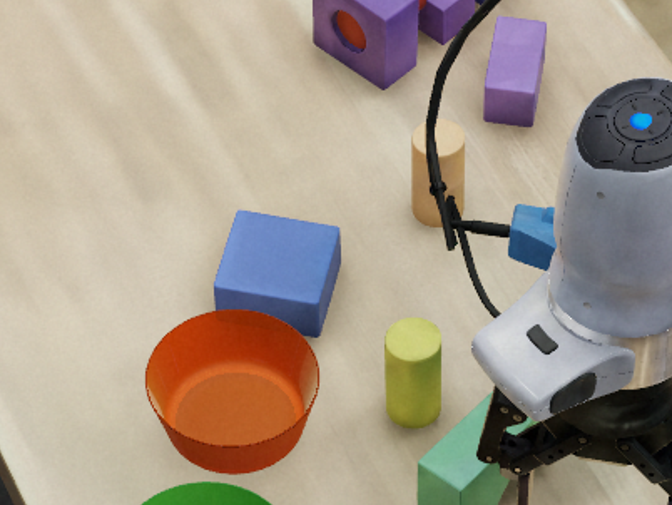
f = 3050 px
1. Find the depth of the green bowl at (x=184, y=499). Tell me briefly.
Depth: 2.02 metres.
2. I want to know how far the orange bowl at (x=251, y=415) is from the camera. Answer in a sentence.
The orange bowl at (x=251, y=415) sits about 2.11 metres away.
3. From the camera's point of view, which is nearer: point (x=584, y=440) or point (x=229, y=176)? Tell me briefly.
Going with point (x=584, y=440).
4. Estimate the camera's range to the purple block at (x=398, y=4). Tell me briefly.
2.27 metres from the camera.
5. i need the depth for point (x=29, y=223)
Tell me briefly.
Estimated at 2.24 metres.
6. Which is closer to where the photo was taken from, point (x=622, y=137) or point (x=432, y=350)? Tell me briefly.
Point (x=622, y=137).
